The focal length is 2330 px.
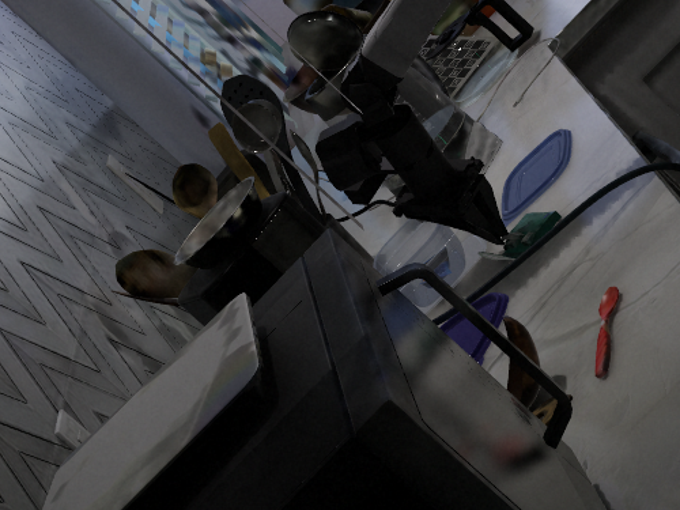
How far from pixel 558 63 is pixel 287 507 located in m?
1.792

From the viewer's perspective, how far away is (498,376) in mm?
2470

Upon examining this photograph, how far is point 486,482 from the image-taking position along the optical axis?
60.50 inches

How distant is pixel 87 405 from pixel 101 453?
720 millimetres

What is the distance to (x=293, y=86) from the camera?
13.614 feet

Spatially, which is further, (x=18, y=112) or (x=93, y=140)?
(x=93, y=140)

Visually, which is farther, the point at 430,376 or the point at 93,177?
the point at 93,177

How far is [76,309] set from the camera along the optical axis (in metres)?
2.925

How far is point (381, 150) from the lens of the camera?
105.37 inches

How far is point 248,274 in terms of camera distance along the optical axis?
8.748 feet

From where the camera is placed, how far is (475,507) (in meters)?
1.528

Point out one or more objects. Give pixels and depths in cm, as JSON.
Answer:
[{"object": "round metal bowl", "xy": [231, 208], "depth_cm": 278.2}]

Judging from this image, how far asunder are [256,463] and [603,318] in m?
0.743

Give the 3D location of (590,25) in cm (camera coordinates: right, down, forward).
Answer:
(36.2, -33.1, 334.7)

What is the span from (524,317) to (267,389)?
0.812 m

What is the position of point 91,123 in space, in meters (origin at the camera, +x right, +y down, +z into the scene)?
(-0.419, -0.223, 3.923)

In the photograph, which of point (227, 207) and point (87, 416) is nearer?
point (87, 416)

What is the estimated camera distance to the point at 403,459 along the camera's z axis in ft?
4.975
